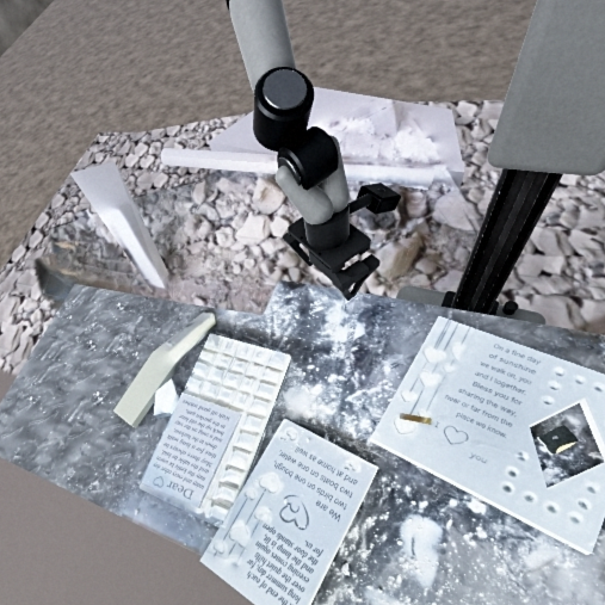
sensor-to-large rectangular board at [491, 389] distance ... 63 centimeters
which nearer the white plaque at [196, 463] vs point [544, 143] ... The white plaque at [196, 463]
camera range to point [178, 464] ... 58 centimeters
